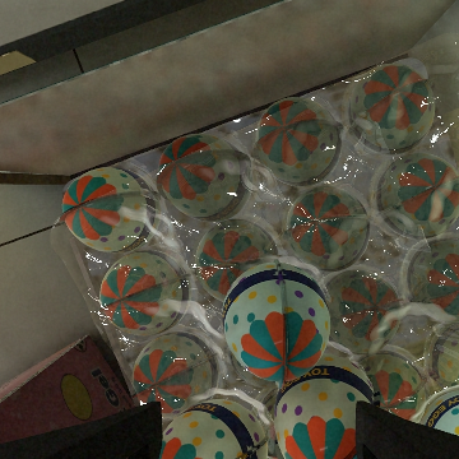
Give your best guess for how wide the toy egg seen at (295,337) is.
roughly 5 centimetres
